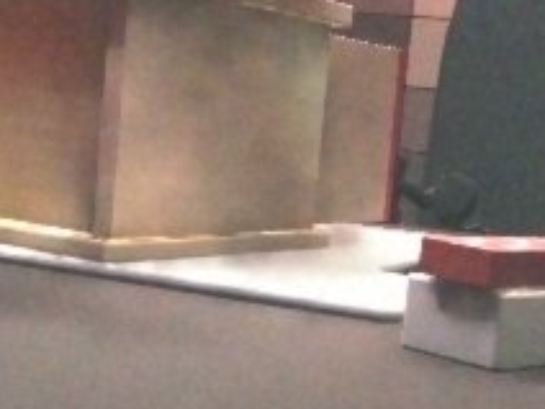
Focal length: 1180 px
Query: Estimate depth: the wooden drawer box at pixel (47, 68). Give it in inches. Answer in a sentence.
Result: Its depth is about 17.7 in.
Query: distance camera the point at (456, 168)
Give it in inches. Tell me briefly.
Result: Close to 54.3 in.
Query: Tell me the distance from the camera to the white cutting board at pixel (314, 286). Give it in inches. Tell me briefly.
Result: 16.3 in or so.
